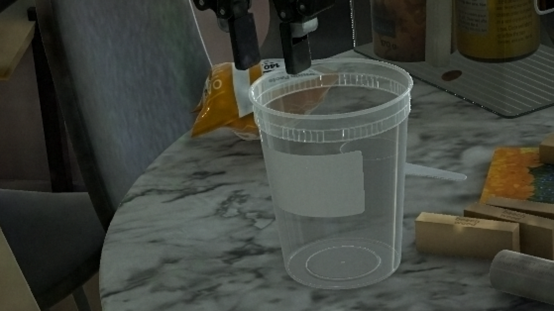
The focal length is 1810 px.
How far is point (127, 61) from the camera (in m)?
2.081
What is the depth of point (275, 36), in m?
2.666
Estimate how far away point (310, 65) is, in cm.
126.4
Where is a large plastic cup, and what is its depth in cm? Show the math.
Position in the image: (322, 203)
Opposite edges: (331, 58), (331, 288)
Apparent size = 288 - 58 = 230 px
True size ≈ 16.8 cm
Depth = focal length * true size / apparent size = 1810 * 16.8 / 230 = 132.2 cm
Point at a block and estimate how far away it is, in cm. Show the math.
Position in the image: (474, 230)
Opposite edges: (415, 231), (519, 243)
Apparent size = sqrt((519 - 415)^2 + (243 - 231)^2) = 105 px
True size ≈ 7.6 cm
Depth = focal length * true size / apparent size = 1810 * 7.6 / 105 = 131.0 cm
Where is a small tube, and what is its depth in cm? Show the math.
Position in the image: (506, 269)
Opposite edges: (519, 296), (529, 255)
Apparent size = sqrt((529 - 519)^2 + (296 - 255)^2) = 42 px
True size ≈ 2.8 cm
Depth = focal length * true size / apparent size = 1810 * 2.8 / 42 = 120.7 cm
